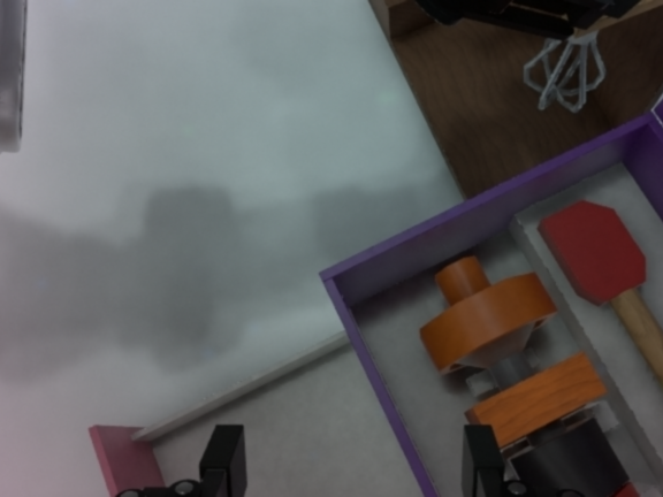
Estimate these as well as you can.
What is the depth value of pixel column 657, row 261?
Approx. 25.1 centimetres
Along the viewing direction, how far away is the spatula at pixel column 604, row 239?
Approx. 24.6 centimetres
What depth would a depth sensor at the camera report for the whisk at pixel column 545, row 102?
Approx. 29.5 centimetres
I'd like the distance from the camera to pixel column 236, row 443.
Approx. 14.7 centimetres
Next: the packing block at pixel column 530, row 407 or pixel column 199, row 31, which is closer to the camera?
The packing block at pixel column 530, row 407
